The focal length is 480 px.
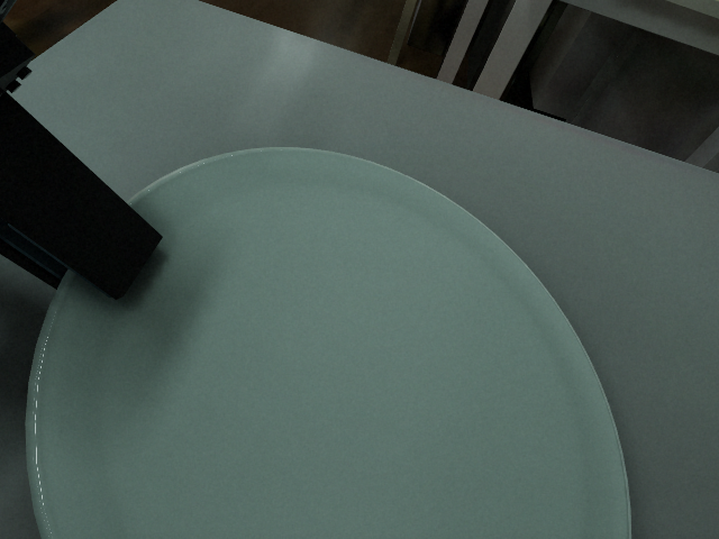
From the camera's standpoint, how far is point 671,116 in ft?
4.398

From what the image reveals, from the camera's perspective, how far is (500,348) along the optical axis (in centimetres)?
23.3

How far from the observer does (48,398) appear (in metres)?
0.135

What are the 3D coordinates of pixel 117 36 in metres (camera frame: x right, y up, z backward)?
(-0.177, 0.170, -0.341)

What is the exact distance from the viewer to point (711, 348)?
294mm

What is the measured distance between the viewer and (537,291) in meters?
0.263

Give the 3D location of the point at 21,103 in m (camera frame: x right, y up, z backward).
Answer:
(-0.199, 0.098, -0.274)

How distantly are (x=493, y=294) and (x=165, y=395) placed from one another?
0.169m

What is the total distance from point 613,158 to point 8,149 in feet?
1.397

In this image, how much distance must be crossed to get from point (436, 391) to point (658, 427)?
13.0 centimetres

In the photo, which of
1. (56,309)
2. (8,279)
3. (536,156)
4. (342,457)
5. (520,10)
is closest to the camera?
(56,309)

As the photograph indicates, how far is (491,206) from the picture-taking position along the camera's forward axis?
1.074ft

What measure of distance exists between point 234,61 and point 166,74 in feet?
0.182

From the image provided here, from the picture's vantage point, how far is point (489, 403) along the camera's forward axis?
0.211 meters

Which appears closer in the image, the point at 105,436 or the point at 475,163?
the point at 105,436

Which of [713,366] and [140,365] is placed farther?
[713,366]

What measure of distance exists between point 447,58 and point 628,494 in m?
1.819

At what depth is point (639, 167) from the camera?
1.358ft

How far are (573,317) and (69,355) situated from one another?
25.3 centimetres

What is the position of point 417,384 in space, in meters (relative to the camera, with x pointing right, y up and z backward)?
(0.024, -0.048, -0.200)

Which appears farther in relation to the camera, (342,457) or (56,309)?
(342,457)

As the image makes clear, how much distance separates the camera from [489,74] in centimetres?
104.1

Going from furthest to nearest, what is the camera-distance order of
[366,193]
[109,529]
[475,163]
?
[475,163], [366,193], [109,529]
